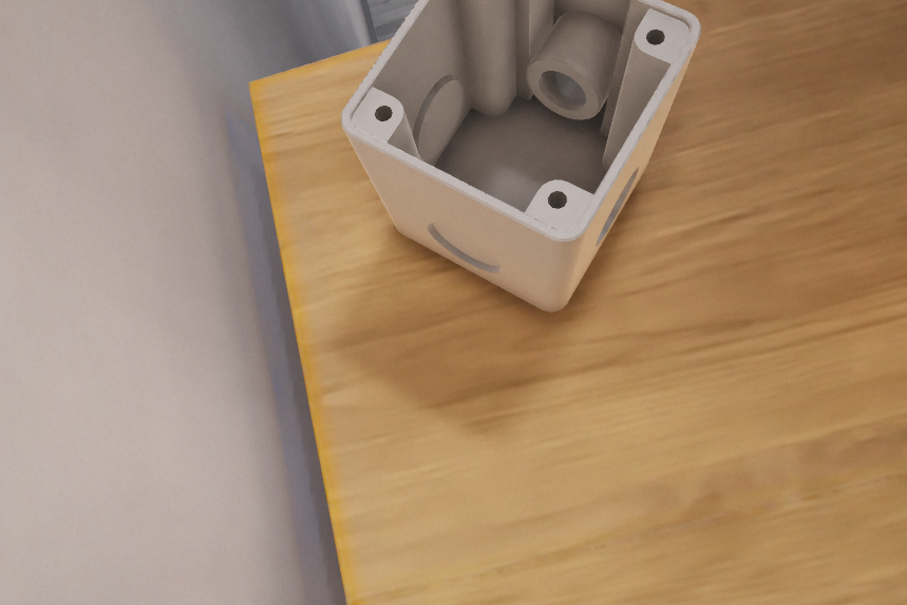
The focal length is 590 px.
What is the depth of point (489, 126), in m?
0.173
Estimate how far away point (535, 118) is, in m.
0.172
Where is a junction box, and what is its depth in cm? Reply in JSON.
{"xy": [474, 132], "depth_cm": 17.3}
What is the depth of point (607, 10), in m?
0.144
